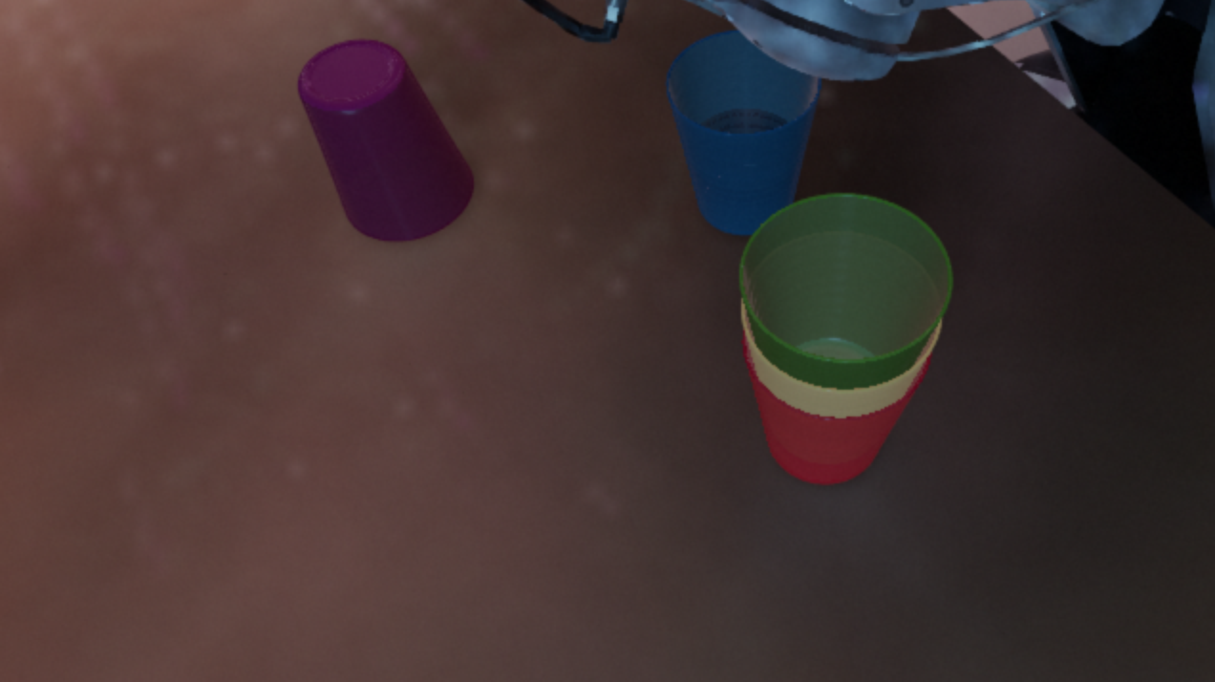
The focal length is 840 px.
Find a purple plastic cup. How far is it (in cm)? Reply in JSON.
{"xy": [363, 90], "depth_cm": 42.2}
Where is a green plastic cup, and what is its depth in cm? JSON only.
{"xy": [839, 298], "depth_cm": 36.8}
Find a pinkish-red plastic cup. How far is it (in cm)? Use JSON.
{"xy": [809, 453], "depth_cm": 36.7}
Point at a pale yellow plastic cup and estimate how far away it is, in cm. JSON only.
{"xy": [831, 407], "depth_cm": 32.2}
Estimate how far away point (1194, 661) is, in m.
0.361
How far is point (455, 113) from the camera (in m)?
0.533
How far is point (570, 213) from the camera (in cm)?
49.1
